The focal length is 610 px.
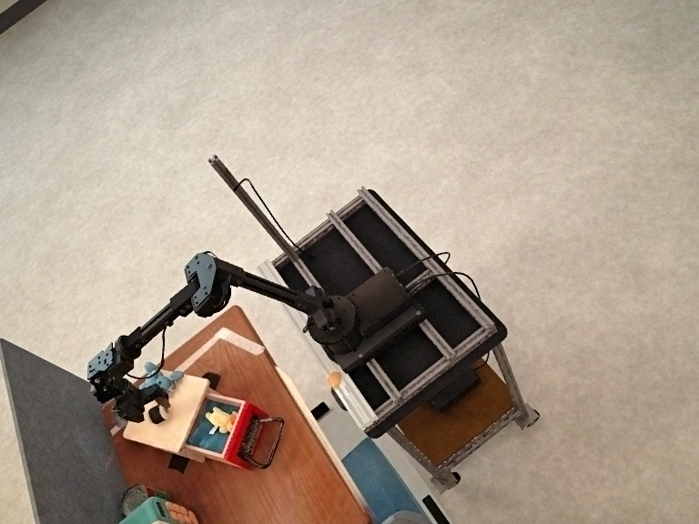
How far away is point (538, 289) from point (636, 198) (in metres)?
0.432

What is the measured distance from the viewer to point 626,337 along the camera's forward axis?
1711 millimetres

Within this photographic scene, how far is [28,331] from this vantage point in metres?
2.600

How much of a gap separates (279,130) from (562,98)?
1.186m

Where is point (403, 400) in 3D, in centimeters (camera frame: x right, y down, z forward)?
(10.4, 26.5, 116.2)

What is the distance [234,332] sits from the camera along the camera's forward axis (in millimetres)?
1373

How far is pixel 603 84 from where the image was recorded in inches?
86.27

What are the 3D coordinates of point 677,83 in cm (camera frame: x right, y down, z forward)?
(112.5, -61.3, 208.2)

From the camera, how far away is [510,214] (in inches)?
80.77

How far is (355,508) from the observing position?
42.47 inches

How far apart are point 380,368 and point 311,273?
0.329 m

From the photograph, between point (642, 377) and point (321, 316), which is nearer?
point (321, 316)

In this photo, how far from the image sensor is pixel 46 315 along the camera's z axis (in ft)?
8.572

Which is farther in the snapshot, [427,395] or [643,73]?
[643,73]

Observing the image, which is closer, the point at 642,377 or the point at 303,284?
the point at 303,284

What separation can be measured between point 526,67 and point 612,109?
1.315ft

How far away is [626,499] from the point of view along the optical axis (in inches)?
59.46

